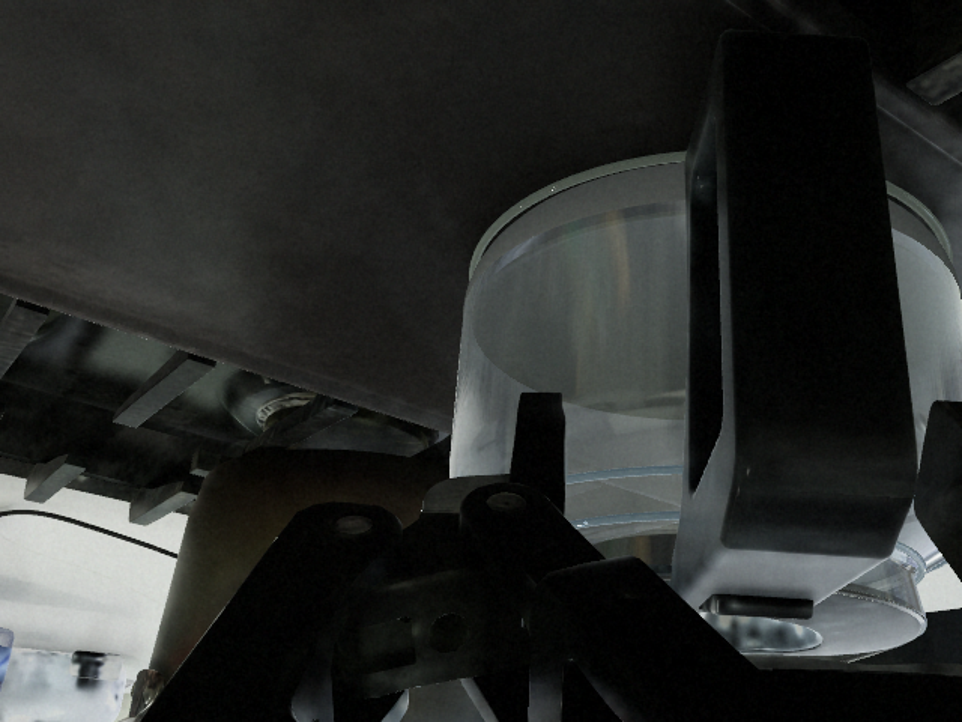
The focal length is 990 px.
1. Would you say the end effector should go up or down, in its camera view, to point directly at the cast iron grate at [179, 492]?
down
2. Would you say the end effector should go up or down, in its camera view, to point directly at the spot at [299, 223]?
up
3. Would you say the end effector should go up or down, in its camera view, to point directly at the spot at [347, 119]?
up
